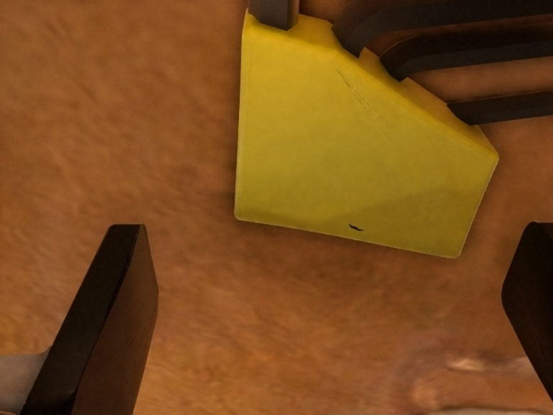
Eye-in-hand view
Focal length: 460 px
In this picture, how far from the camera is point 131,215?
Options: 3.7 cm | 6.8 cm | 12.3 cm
12.3 cm
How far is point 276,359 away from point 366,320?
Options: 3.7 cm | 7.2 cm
3.7 cm
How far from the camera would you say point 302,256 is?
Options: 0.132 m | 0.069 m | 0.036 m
0.132 m
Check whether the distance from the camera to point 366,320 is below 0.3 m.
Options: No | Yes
Yes
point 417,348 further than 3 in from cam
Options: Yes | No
Yes
